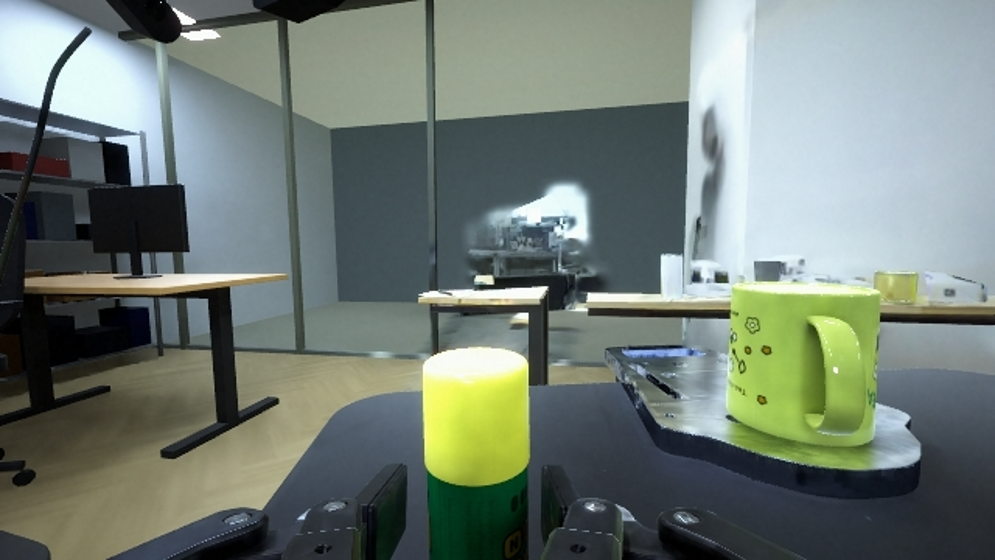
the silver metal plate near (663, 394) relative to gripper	right: 15 cm, up: 1 cm and forward: 21 cm
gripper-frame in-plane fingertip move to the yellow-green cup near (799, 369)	right: 20 cm and up: 3 cm
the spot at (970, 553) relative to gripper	right: 23 cm, down: 5 cm and forward: 6 cm
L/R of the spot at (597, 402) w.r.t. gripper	right
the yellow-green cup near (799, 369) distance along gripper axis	12 cm
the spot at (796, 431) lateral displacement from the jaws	right: 20 cm
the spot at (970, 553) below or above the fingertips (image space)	below
